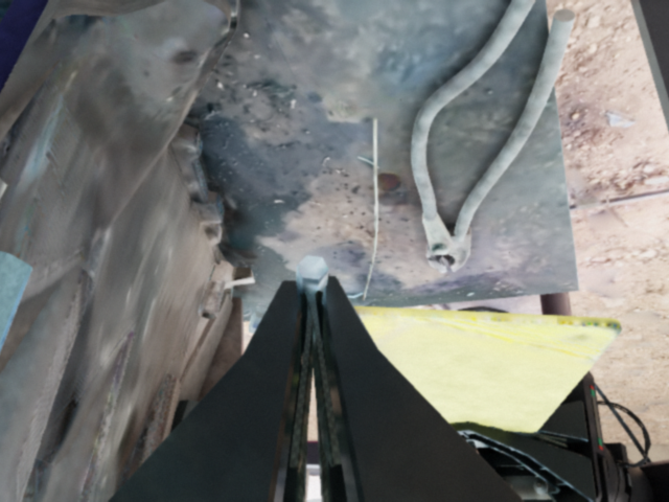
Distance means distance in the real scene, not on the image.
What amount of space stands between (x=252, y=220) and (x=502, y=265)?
0.666 ft

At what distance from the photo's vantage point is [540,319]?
15.8 cm

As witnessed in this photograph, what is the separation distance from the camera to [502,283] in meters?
0.482

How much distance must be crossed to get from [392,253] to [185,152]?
0.190 metres

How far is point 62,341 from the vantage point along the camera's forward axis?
0.254 metres

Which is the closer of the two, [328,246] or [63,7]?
[63,7]

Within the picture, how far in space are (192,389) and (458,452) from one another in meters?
0.440

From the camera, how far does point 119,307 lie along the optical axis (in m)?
0.316

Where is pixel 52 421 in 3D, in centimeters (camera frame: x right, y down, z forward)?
(-13.9, 8.4, 26.9)

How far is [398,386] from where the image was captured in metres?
0.078

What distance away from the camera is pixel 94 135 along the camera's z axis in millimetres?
256

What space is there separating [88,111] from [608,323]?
0.223m

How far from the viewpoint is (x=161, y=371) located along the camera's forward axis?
0.397 metres

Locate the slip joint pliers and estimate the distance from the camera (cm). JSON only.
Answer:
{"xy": [448, 242], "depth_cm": 41.1}

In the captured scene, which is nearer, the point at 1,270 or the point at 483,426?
the point at 1,270

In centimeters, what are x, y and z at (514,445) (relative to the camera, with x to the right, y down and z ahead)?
(8.2, 8.8, 25.8)

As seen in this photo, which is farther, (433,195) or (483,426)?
(433,195)

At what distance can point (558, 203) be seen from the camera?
38.0 cm
